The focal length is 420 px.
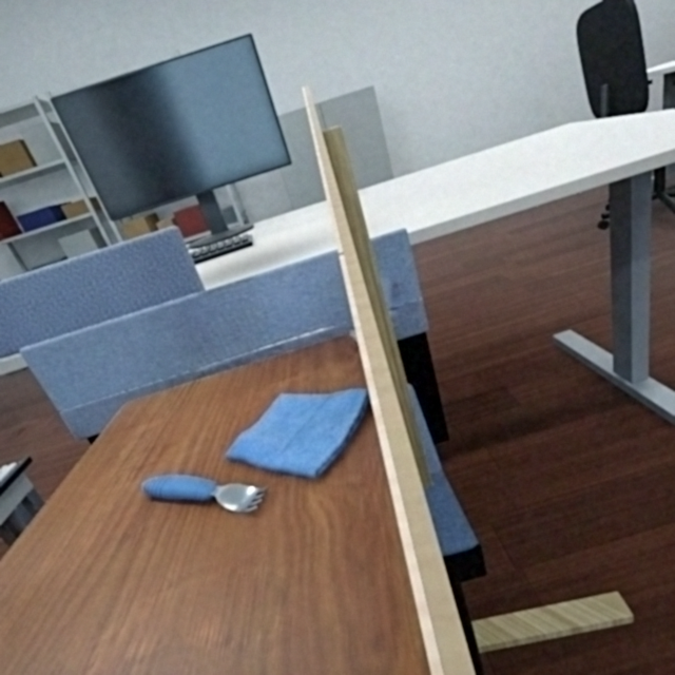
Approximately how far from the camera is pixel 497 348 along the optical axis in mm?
1632

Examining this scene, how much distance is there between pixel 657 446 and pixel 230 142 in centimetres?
131.8

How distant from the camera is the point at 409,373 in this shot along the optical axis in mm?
694

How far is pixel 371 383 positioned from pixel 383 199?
927 mm

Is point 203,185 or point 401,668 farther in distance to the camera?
point 203,185

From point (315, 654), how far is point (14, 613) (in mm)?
250

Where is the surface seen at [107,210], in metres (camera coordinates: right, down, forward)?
(-0.621, -0.343, 1.134)

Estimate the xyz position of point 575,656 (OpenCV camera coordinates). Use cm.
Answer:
(39.9, 53.5, 70.5)

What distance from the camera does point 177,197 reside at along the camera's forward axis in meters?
1.14

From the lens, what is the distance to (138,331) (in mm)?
601

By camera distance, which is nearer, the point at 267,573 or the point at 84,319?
the point at 267,573

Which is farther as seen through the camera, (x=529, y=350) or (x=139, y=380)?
(x=529, y=350)

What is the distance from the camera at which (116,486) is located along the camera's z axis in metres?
0.43

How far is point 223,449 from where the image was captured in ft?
1.42

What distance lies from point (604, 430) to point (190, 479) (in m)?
1.13

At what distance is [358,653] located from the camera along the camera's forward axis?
224 mm

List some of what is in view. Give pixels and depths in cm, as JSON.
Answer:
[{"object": "blue cloth", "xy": [310, 421], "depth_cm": 41.7}, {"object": "blue-handled fork", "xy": [160, 487], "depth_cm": 38.2}]

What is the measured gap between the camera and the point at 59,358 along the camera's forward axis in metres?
0.60
